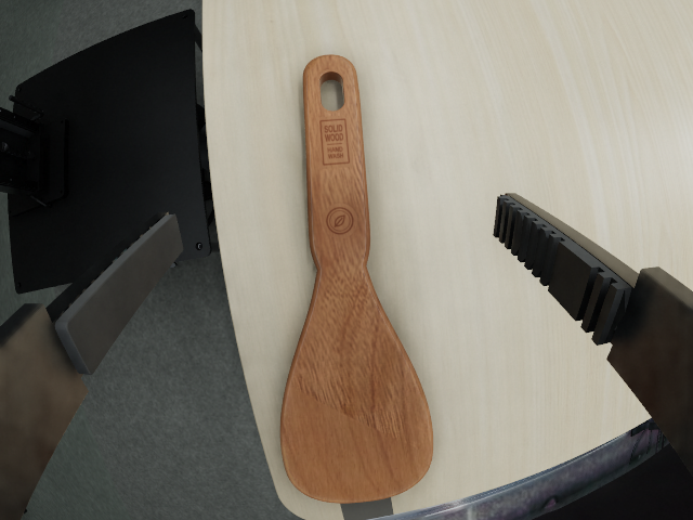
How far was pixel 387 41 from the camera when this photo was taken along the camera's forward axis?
0.16 metres

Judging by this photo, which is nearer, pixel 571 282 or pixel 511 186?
pixel 571 282

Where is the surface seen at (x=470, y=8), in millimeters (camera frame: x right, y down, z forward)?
(69, -140, 157)

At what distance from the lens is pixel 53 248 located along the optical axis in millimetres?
545

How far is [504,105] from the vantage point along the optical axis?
15.9 centimetres

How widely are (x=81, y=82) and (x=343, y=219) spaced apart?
758 millimetres

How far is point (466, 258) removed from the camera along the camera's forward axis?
15.9 centimetres

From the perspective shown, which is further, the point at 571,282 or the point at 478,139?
the point at 478,139

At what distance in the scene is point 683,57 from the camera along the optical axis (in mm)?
163

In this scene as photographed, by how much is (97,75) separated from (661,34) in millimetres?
863

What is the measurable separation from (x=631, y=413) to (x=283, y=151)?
10.19 inches

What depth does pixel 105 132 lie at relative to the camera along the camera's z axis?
1.789 ft

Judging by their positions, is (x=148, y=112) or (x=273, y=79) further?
(x=148, y=112)

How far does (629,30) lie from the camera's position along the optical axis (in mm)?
161

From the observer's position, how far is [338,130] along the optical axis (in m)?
0.15

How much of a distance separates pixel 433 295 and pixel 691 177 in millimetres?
215

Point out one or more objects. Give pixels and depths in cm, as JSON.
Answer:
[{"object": "brown wooden spatula", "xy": [386, 447], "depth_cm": 15.5}]

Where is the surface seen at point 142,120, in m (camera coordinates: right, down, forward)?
(-0.371, -0.253, 0.548)
